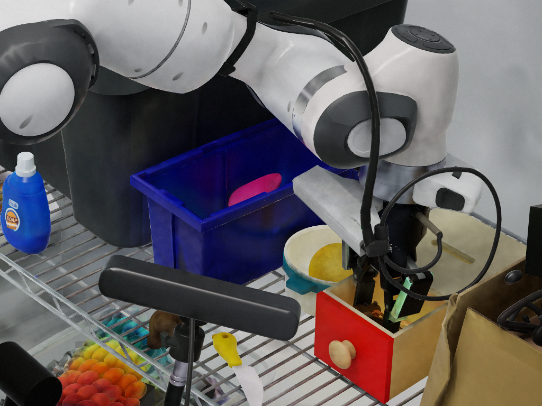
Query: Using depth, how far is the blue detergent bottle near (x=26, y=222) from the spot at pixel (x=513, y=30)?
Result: Roughly 3.5 feet
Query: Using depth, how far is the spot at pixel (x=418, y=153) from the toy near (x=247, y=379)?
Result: Roughly 1.1 feet
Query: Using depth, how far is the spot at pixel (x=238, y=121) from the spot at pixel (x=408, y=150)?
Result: Roughly 1.4 feet
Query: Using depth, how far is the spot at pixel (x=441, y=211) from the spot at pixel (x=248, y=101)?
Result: Roughly 0.9 feet
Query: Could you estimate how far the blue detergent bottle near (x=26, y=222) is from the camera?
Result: Roughly 6.8 feet
